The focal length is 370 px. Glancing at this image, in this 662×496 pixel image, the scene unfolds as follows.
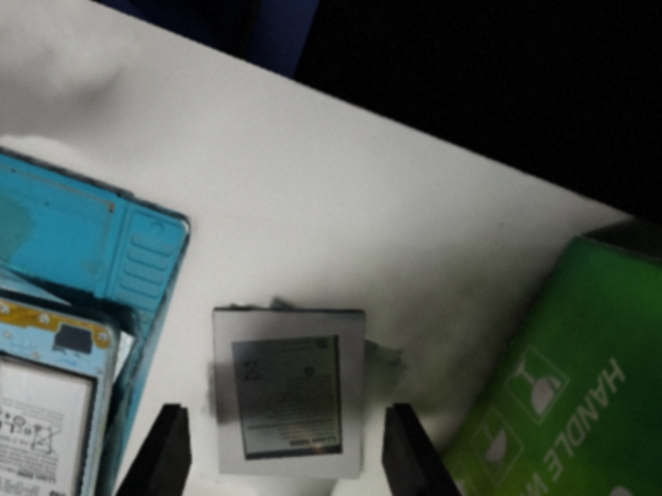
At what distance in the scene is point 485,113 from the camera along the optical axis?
2.965 feet

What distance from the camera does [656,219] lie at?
1.026m

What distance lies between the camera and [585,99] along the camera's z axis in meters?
0.926

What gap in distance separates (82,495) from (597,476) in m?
0.200

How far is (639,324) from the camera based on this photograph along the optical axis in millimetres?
128

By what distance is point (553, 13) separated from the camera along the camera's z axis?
870mm

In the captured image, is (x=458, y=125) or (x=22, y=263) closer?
(x=22, y=263)

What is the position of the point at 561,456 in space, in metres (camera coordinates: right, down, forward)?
(0.075, 0.070, 0.134)

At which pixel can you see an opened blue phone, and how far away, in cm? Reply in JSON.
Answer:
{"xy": [28, 416], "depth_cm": 14.0}

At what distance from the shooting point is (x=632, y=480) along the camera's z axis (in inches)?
4.45

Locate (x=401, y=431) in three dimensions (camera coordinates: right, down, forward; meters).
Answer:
(0.024, 0.066, 0.136)

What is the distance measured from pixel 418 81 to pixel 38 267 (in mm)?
875

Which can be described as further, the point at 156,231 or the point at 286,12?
the point at 286,12

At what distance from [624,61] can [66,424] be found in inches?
46.40

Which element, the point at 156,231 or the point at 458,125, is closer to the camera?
the point at 156,231

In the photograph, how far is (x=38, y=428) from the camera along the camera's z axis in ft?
0.464

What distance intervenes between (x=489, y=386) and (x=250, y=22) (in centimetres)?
81.2

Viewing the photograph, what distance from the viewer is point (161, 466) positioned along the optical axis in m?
0.110
